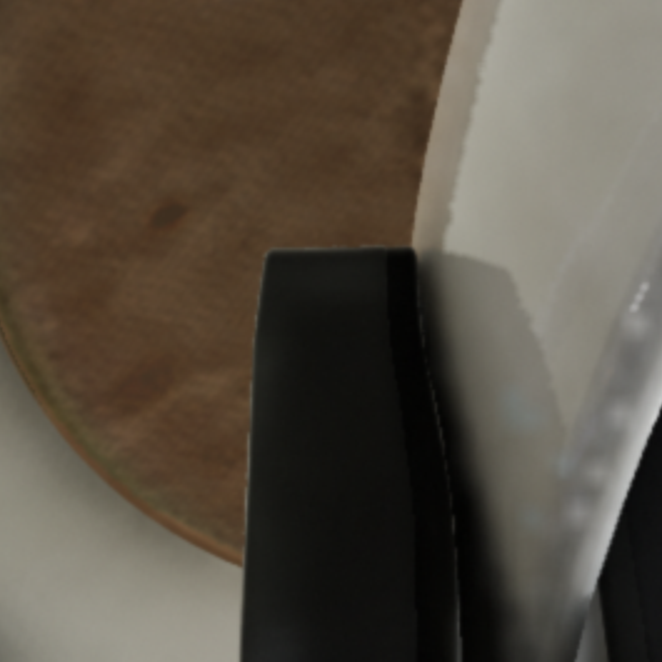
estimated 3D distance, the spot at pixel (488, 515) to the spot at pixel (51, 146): 11.4 centimeters.
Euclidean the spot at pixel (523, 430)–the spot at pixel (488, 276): 0.7 centimeters.
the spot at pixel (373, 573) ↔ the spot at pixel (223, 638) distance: 19.1 centimeters.
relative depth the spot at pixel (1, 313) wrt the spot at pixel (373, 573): 12.2 centimeters.
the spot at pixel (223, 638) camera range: 25.8 centimeters.
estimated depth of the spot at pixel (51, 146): 18.0 centimeters.
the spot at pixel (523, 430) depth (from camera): 6.9 centimeters.
